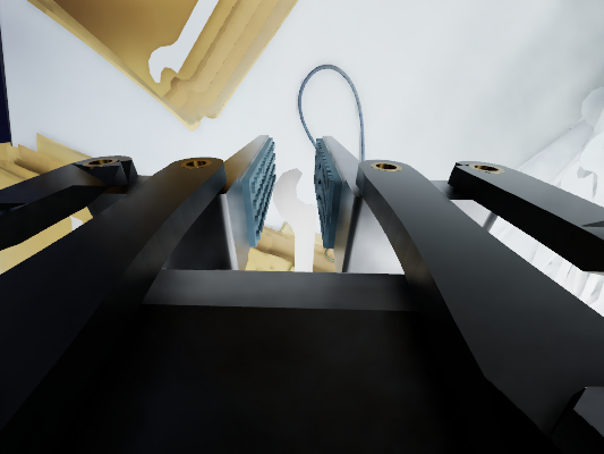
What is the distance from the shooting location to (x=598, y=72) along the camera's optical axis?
19.0 centimetres

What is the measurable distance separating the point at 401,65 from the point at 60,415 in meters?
0.249

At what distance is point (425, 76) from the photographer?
193mm

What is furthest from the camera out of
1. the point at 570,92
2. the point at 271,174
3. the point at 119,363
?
the point at 570,92

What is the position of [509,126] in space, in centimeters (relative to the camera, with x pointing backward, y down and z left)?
(-21.0, -9.2, -18.7)

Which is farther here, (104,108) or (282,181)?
(104,108)

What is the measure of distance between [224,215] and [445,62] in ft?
0.777

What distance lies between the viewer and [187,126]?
0.212 m

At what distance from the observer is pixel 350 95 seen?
0.656ft

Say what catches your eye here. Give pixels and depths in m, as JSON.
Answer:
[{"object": "white strip", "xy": [307, 223], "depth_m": 0.121}, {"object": "brown sheet", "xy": [142, 22], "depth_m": 0.170}]

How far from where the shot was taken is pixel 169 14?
16.8cm

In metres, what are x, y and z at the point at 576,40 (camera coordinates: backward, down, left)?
(-0.181, -0.145, -0.211)

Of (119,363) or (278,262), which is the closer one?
(119,363)

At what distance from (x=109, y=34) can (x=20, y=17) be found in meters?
0.081

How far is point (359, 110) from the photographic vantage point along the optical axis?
0.664 ft

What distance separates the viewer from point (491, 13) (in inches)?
6.83

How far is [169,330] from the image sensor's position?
19 millimetres

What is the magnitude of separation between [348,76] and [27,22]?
0.277 metres
